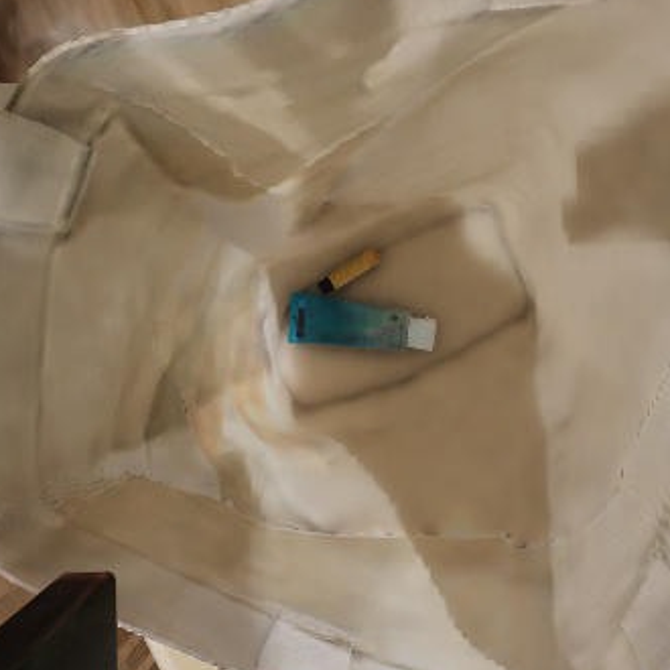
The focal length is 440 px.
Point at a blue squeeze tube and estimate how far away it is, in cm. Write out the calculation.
Location: (315, 323)
Edge pixels: (290, 317), (407, 326)
Size in pixels = √((407 - 290)² + (326 - 317)²) = 117 px
True size ≈ 12.0 cm
Distance = focal length · true size / size in pixels = 440 · 12.0 / 117 = 45.1 cm
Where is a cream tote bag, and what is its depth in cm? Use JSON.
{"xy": [488, 526], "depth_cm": 25.8}
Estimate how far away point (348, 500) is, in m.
0.282
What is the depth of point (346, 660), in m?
0.172
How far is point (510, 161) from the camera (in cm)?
31.4
